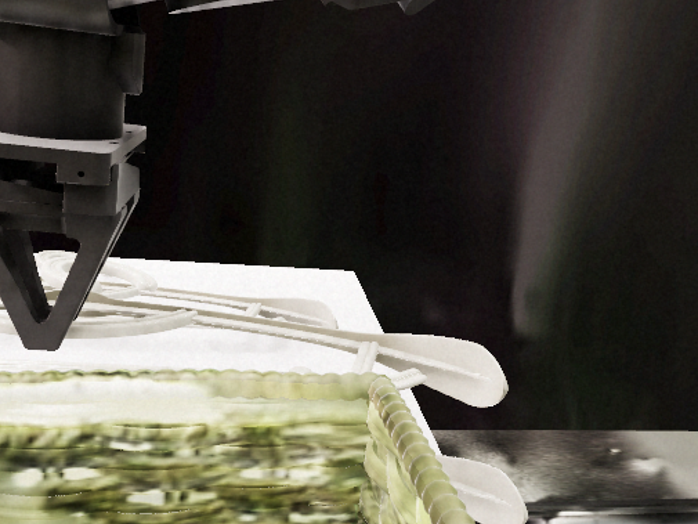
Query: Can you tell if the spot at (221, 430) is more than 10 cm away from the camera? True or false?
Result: True
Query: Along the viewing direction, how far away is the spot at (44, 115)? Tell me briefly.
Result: Roughly 34.0 cm.
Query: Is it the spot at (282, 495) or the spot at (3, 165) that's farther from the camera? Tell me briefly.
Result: The spot at (3, 165), I'd say.
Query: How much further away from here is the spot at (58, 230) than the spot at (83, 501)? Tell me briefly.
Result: by 14.6 cm
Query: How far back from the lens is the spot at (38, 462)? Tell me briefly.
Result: About 21.1 cm from the camera.
